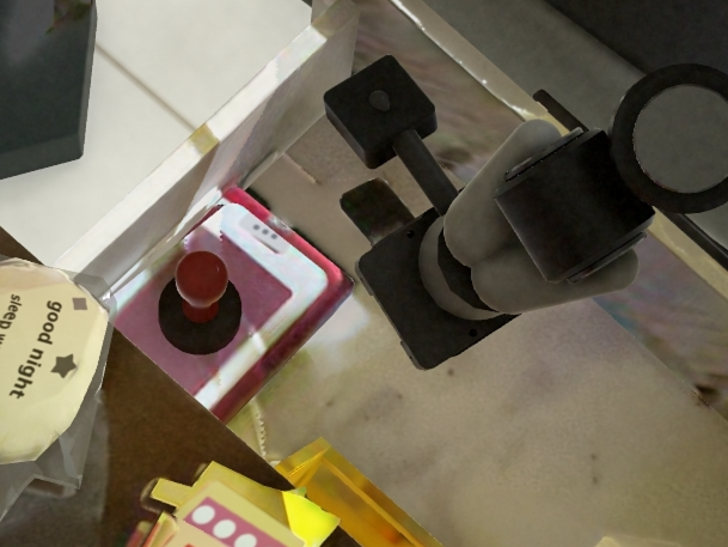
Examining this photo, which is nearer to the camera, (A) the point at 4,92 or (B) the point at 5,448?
(B) the point at 5,448

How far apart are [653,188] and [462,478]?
0.970 ft

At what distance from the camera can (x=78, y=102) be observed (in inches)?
60.21

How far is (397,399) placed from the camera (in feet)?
3.981

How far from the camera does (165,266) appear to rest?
119.5 cm

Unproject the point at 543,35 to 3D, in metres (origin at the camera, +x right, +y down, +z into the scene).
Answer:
(0.113, -0.150, 1.418)

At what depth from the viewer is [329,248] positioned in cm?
124.0

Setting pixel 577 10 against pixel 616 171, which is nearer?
pixel 616 171

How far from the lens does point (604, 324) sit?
1.238 meters

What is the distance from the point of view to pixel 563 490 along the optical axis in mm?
1204

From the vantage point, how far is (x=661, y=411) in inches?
48.19

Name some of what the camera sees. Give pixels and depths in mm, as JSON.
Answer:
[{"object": "red stamp", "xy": [188, 323], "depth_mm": 1168}]

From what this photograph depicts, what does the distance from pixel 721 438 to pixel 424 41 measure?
0.898ft

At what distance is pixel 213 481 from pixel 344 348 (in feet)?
1.132

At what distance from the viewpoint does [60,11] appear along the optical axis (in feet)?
5.082

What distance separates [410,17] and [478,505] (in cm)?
26.2

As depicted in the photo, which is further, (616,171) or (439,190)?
(439,190)

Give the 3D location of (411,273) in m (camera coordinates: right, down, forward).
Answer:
(0.023, 0.000, 1.093)
